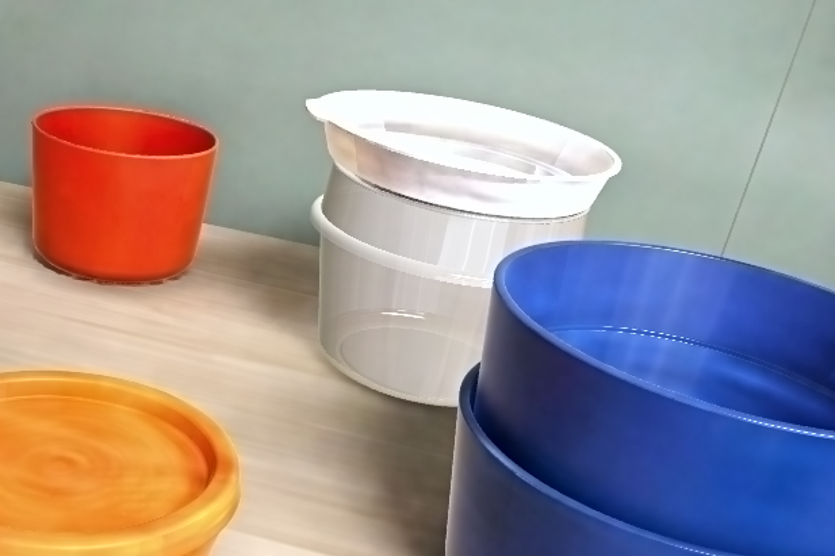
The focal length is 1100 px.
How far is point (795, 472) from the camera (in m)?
0.207
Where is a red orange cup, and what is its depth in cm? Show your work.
Position in the image: (115, 217)
Edge pixels: (32, 184), (205, 205)
Size in the image = √((205 − 32)² + (205 − 184)²) = 174 px
Physical size ≈ 6.6 cm
Distance from the camera = focal length × physical size / size in the image = 1100 × 6.6 / 174 = 41.7 cm
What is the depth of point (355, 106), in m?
0.387
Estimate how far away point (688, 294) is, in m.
0.298
